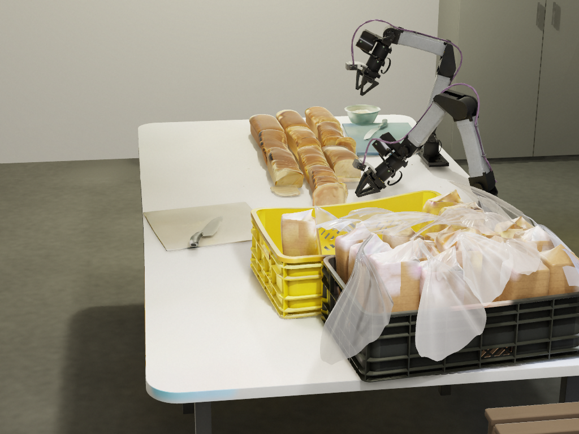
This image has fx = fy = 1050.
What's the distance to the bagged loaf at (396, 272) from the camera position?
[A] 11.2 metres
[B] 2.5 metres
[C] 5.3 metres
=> B
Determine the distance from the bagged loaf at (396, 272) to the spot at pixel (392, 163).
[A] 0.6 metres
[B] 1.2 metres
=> B
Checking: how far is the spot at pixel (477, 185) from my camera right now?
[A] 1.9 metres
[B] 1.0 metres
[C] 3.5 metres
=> C
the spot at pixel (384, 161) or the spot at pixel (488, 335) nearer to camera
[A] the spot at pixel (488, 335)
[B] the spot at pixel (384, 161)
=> A
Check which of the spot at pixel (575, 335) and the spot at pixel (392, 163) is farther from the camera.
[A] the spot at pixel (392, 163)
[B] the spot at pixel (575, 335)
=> A
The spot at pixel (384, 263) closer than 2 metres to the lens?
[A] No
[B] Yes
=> A
